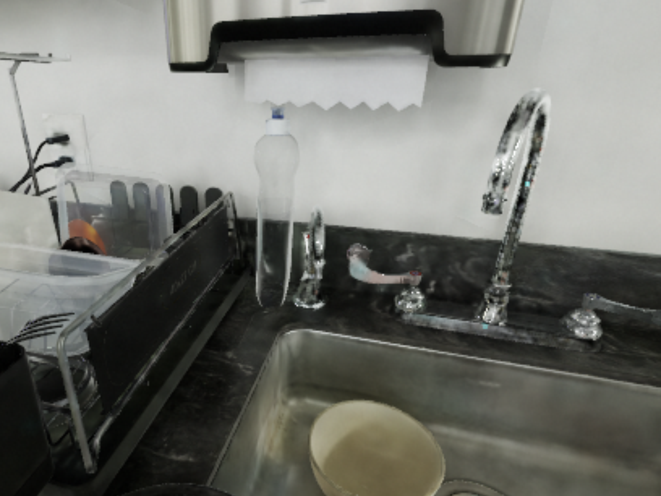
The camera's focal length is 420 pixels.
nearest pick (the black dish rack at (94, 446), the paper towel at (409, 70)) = the black dish rack
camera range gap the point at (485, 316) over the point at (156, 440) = 24.2 centimetres
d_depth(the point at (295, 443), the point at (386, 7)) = 17.8 centimetres
